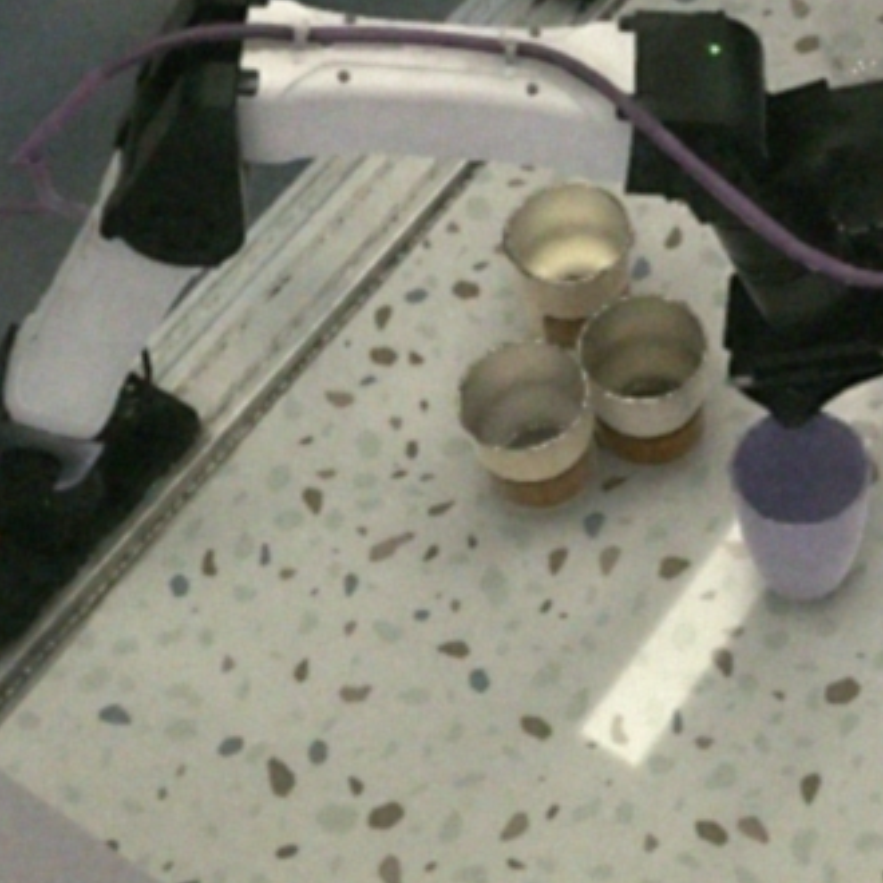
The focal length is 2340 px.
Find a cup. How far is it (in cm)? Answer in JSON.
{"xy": [656, 429], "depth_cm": 138.1}
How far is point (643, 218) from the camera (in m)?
1.531
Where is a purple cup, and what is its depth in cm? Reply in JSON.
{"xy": [777, 482], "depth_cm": 136.2}
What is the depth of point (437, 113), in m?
1.069
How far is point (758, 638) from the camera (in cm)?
135.7
